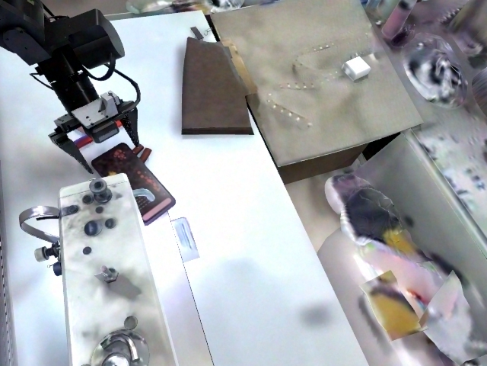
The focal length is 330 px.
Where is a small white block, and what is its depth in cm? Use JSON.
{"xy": [354, 66], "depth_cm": 84.0}
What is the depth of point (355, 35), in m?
0.936
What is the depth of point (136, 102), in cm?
54.2
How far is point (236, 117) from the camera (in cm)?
71.5
